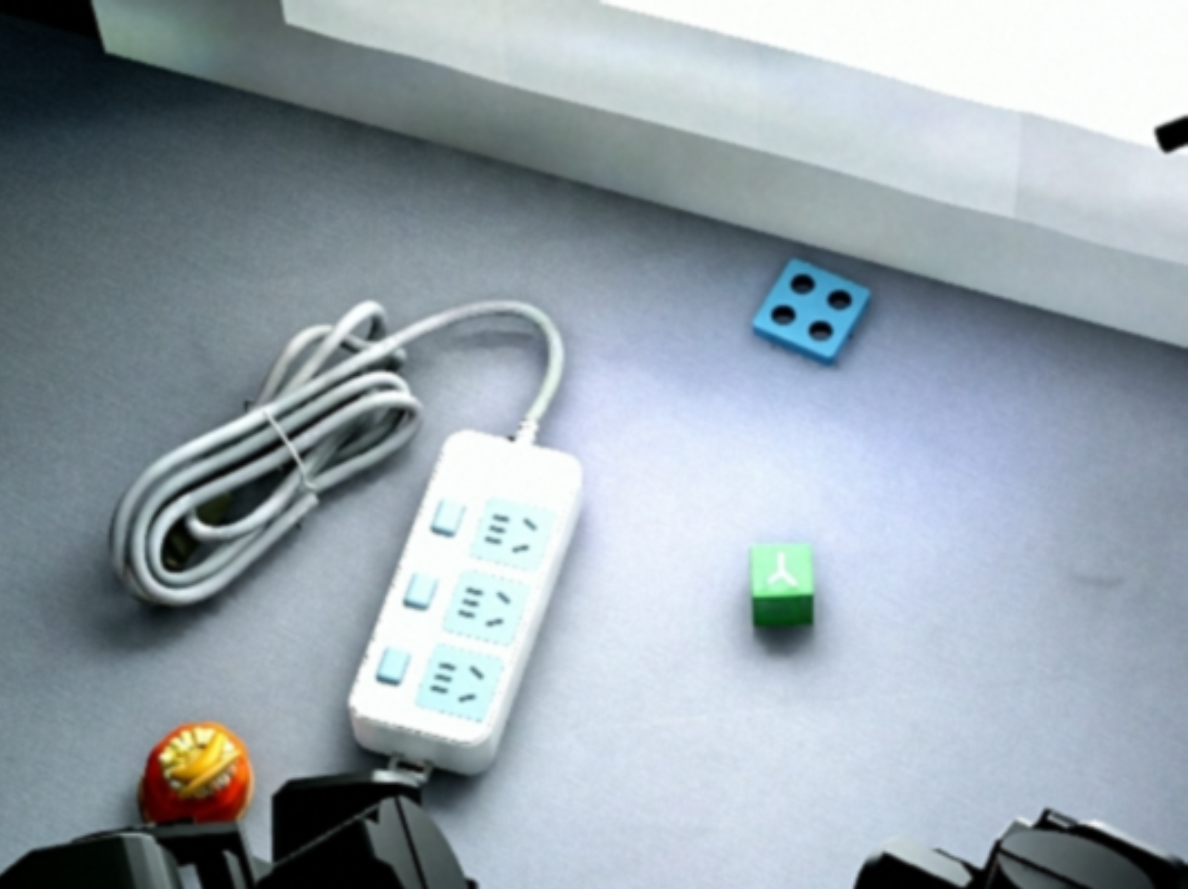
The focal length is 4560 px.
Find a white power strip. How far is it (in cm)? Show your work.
Pixel: (504, 569)
Endpoints: (394, 572), (539, 625)
Span in pixels = sqrt((539 - 394)**2 + (625 - 572)**2) = 154 px
Actual span ~ 7.3 cm
Distance from the camera = focal length * actual span / span in pixels = 4560 * 7.3 / 154 = 216.2 cm
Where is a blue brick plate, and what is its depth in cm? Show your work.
Pixel: (814, 310)
Endpoints: (769, 294), (853, 330)
Span in pixels = sqrt((853 - 769)**2 + (330 - 294)**2) = 91 px
Actual span ~ 4.6 cm
Distance from the camera = focal length * actual span / span in pixels = 4560 * 4.6 / 91 = 230.5 cm
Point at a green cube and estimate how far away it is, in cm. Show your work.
Pixel: (790, 580)
Endpoints: (780, 543), (783, 625)
Span in pixels = sqrt((783 - 780)**2 + (625 - 543)**2) = 82 px
Actual span ~ 4.0 cm
Distance from the camera = focal length * actual span / span in pixels = 4560 * 4.0 / 82 = 222.4 cm
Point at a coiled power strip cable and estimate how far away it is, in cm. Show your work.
Pixel: (183, 511)
Endpoints: (116, 575), (403, 349)
Span in pixels = sqrt((403 - 116)**2 + (575 - 349)**2) = 365 px
Actual span ~ 18.5 cm
Distance from the camera = focal length * actual span / span in pixels = 4560 * 18.5 / 365 = 231.1 cm
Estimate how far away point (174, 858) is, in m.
1.776
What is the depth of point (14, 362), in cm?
228.9
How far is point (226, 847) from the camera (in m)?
1.771
